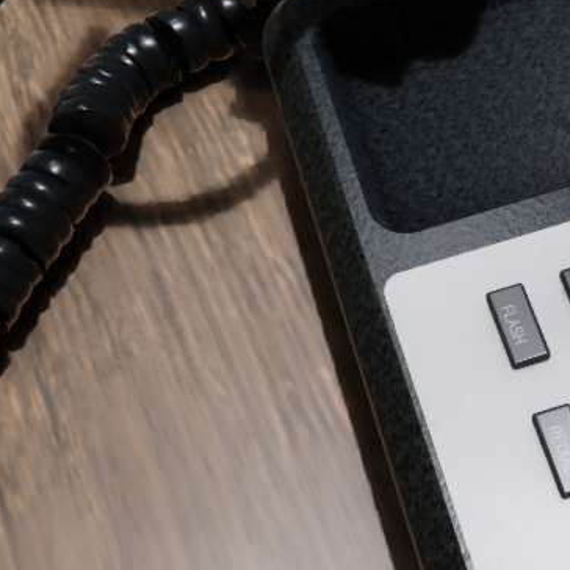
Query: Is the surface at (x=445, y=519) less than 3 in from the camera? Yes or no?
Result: No.
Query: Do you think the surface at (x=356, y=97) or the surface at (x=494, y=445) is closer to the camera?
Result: The surface at (x=494, y=445).
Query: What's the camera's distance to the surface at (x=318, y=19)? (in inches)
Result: 8.0 in.
